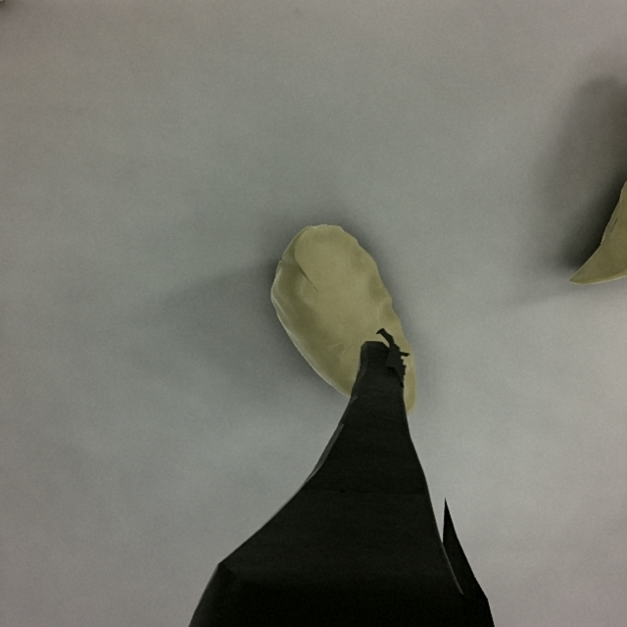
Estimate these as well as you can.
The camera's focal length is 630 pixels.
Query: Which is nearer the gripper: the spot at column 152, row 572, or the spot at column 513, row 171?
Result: The spot at column 513, row 171 is the nearer one.
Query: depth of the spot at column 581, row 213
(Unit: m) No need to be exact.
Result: Its depth is about 0.17 meters.
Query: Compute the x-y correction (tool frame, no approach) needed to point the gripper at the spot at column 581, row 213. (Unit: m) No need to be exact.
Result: Translate 0.03 meters right and 0.01 meters up.
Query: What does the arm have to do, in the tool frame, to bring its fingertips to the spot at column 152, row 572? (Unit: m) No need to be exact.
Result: Shift 0.09 meters left, 0.11 meters down and 0.04 meters forward.
